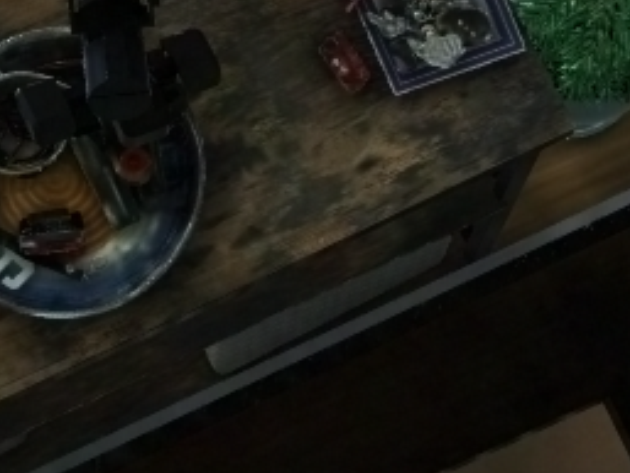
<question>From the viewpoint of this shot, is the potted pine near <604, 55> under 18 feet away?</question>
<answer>yes</answer>
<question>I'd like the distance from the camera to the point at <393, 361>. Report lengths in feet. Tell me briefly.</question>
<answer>Around 13.4 feet.</answer>
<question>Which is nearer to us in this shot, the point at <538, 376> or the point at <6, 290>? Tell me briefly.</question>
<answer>Should be the point at <6, 290>.</answer>
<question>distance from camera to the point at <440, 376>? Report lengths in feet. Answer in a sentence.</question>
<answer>The camera is 13.4 feet from the point at <440, 376>.</answer>
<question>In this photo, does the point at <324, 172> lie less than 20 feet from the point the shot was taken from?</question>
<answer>yes</answer>
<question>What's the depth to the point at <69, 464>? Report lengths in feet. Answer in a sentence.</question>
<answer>It's 12.6 feet away.</answer>
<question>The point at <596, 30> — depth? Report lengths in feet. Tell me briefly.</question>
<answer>Around 12.2 feet.</answer>
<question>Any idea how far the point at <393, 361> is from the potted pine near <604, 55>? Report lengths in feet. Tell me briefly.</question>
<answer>Straight line: 1.8 feet.</answer>
